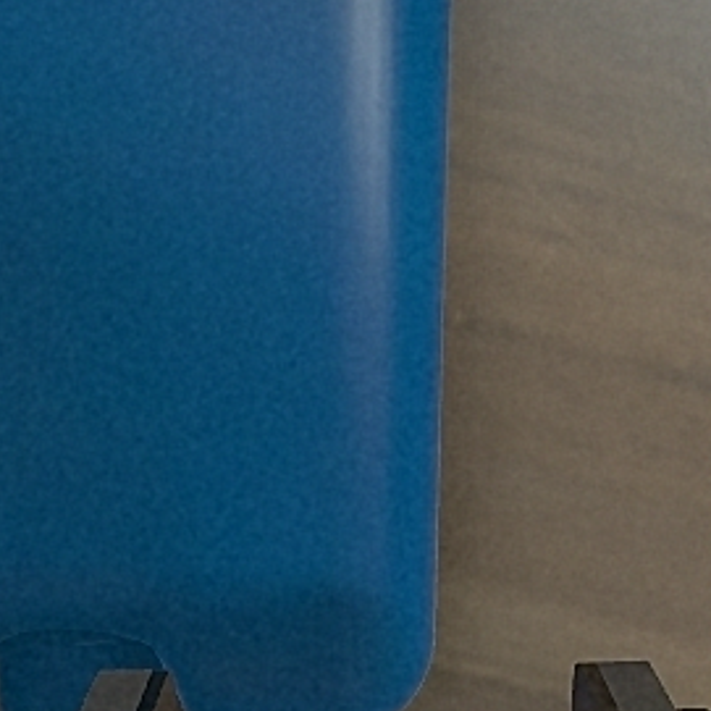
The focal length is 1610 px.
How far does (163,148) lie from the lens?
181 mm

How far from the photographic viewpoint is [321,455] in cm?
18.6

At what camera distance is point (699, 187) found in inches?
8.16

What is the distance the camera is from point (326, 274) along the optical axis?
18.3 cm

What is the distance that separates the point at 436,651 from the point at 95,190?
0.259ft

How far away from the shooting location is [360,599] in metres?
0.190

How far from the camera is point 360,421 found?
0.611 ft

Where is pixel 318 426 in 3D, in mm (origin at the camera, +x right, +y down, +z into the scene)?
(-4, 8, 186)

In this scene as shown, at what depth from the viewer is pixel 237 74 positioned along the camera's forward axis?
0.589ft

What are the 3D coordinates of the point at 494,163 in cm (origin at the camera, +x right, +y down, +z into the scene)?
(1.8, -2.4, 20.7)

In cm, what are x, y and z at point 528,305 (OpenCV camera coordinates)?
(2.2, -0.6, 20.9)

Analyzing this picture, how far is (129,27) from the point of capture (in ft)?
0.587

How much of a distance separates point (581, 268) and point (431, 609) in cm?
4.8

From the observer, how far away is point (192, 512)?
0.187 m
